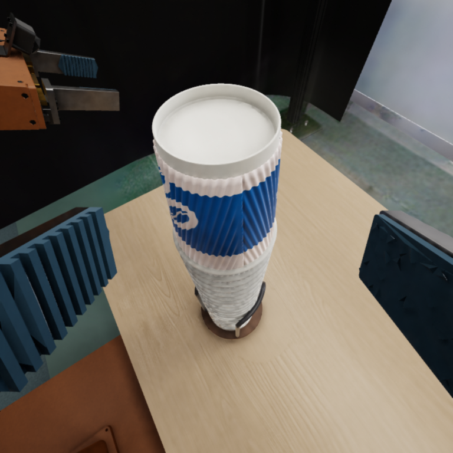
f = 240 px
Does the hand have to go higher or lower in its camera image to point at the cup holder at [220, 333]? Use a full sentence. Answer: To be aimed dead at the cup holder, I should move in my camera view down.
Which way must you shift to be aligned with the cup holder: left or right? Use a full sentence. Answer: From the hand's current position, the cup holder is to the left.
Moving forward 10 cm along where it's aimed, does the hand stay short of the cup holder? Answer: Yes.
How far sideways, vertically and forward or back is the spot at [283, 397] from the tool tip? No need to be exact. Use a full sentence. Answer: The gripper-frame move from the fingertips to the spot at [283, 397] is 8 cm to the right, 35 cm down and 16 cm forward.
